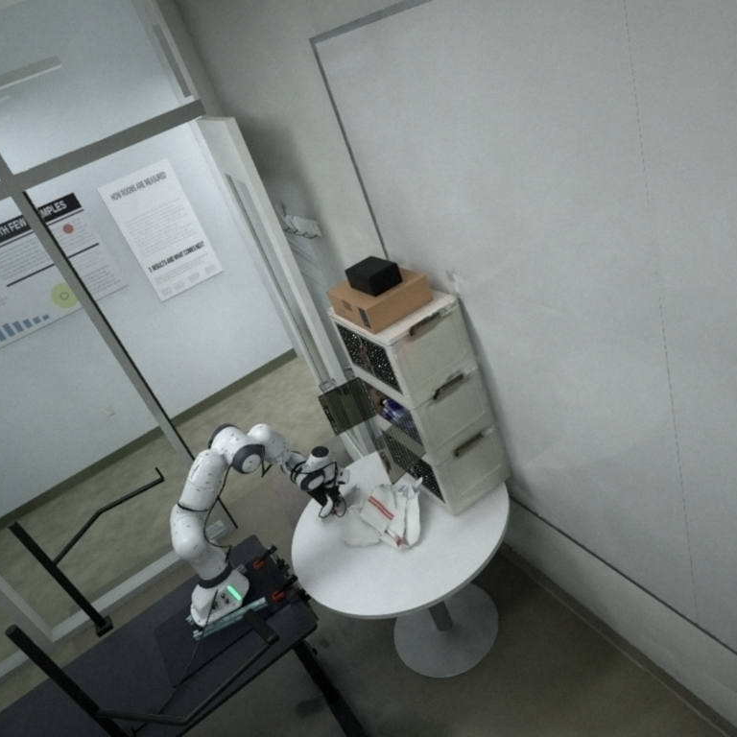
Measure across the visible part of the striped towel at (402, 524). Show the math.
Real size ≈ 20.0 cm
Opposite edges: (395, 546), (412, 498)
Size in the image = sqrt((412 - 395)^2 + (546 - 498)^2) = 51 px
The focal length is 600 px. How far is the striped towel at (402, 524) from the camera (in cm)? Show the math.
Depth = focal length * real size / size in the image = 600 * 20.0 / 51 = 235.3 cm
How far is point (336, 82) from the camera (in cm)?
197.9
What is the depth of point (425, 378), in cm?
206.4
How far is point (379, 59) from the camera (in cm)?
171.2
